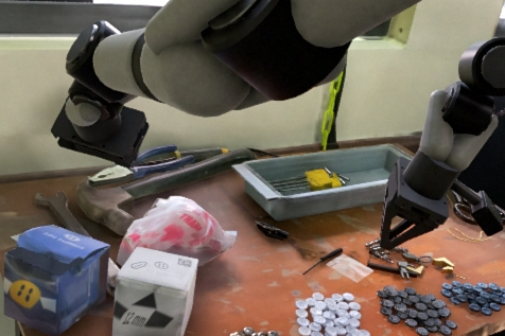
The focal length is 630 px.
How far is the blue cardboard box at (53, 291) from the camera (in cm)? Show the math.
Real size ≈ 11.1 cm
Endpoints: (50, 334), (59, 227)
Size in pixels = √((59 - 50)² + (334 - 227)²) = 107 px
Depth = focal length × real size / size in pixels = 630 × 11.1 / 107 = 65.4 cm
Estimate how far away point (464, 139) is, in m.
0.733
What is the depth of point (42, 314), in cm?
62.4
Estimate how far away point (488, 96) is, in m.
0.731
